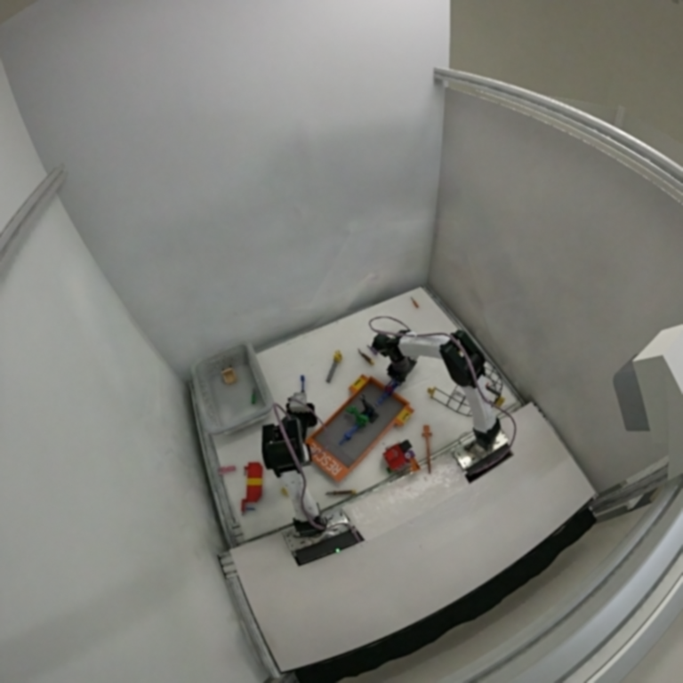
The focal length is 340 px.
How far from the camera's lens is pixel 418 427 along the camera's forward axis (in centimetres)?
115.3

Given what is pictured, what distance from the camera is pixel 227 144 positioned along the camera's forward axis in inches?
32.23

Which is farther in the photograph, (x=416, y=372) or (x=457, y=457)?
(x=416, y=372)

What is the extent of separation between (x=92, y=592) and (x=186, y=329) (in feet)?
3.409

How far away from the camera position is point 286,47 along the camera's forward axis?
0.664 metres

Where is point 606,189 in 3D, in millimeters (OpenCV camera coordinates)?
(647, -370, 583)

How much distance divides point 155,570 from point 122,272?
0.896 m

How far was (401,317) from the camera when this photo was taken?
4.840 feet

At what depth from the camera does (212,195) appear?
3.001 feet

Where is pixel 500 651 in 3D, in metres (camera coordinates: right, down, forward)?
(0.065, 0.128, 0.086)

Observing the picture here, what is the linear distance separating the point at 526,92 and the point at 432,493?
1214 millimetres

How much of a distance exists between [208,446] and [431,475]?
0.838 m

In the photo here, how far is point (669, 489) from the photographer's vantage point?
4.25 inches

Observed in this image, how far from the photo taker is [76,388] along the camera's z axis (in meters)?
0.580

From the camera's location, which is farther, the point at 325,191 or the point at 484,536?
the point at 325,191

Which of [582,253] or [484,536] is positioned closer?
[582,253]

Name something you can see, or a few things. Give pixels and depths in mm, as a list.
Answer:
- rudder [255,480]: 1062 mm
- laundry basket [228,407]: 1253 mm
- engine [395,454]: 1009 mm

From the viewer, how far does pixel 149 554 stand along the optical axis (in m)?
0.569
